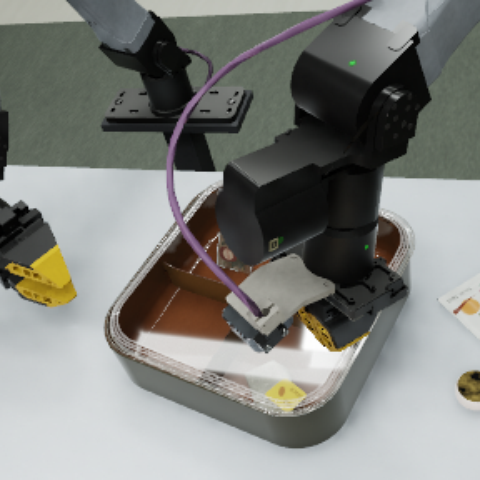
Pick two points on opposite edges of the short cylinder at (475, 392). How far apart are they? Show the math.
Physical size ~ 3.7 cm
Opposite edges: (475, 370), (475, 409)
Size in pixels = 409 - 370 = 39 px
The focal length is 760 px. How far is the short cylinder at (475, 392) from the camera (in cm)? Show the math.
Depth = focal length * physical size / size in pixels = 760 * 3.7 / 39 = 72.1 cm
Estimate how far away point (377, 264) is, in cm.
61.3
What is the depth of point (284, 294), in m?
0.584
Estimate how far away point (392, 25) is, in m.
0.499
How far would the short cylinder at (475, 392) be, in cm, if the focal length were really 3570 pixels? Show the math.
Depth = focal length * physical size / size in pixels = 3570 * 3.7 / 39 = 338.7 cm
